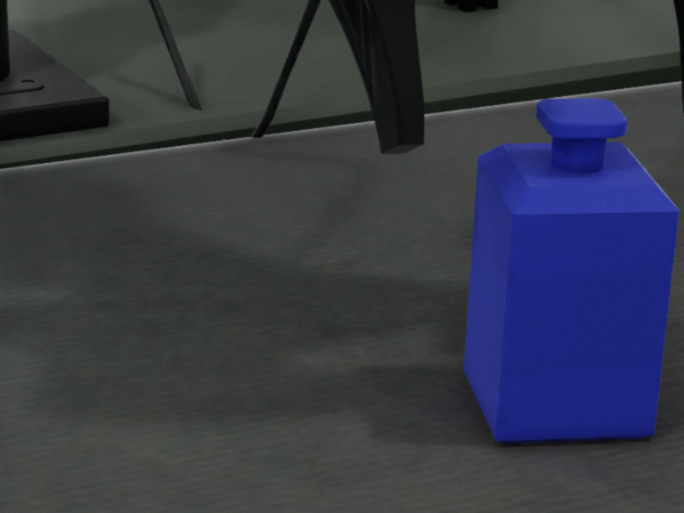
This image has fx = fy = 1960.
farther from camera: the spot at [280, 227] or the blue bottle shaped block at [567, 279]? That's the spot at [280, 227].
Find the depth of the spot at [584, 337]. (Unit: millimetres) 533 millimeters or so.
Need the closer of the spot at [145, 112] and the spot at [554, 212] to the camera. The nearer one is the spot at [554, 212].
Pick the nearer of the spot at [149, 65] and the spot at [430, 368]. Should be the spot at [430, 368].
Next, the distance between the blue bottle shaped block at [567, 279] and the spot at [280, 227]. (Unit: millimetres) 182 millimeters
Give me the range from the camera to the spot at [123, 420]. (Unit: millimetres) Approximately 549 millimeters.
